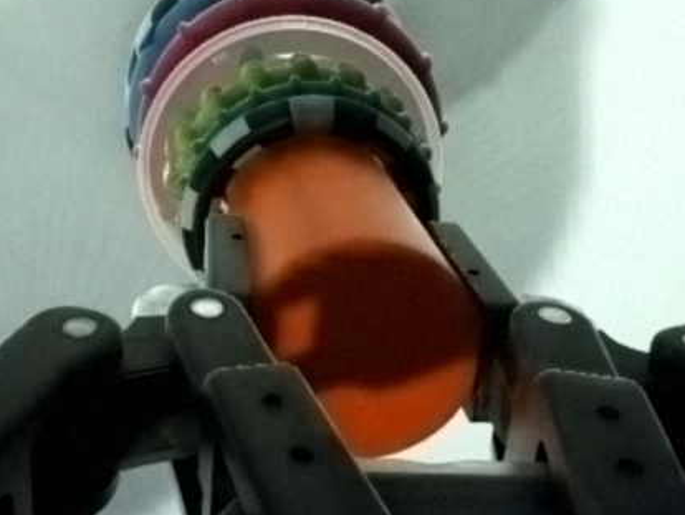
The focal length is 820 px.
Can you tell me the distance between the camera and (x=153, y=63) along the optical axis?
252mm

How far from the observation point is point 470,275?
148 millimetres

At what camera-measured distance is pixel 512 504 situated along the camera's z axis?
98 millimetres

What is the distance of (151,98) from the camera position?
0.750 feet

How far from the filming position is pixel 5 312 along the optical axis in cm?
35.0

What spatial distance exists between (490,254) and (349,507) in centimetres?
30.3

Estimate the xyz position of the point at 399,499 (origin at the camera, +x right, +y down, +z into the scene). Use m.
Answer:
(0.005, 0.025, 0.096)

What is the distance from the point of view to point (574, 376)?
109 mm

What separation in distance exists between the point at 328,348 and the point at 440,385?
0.066 feet

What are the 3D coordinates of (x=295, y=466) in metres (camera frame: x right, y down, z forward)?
(-0.005, 0.020, 0.087)

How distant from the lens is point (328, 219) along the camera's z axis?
14.1 cm

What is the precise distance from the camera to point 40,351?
107 mm

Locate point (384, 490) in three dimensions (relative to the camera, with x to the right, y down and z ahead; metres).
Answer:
(0.004, 0.025, 0.097)

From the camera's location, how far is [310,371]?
13.9 centimetres
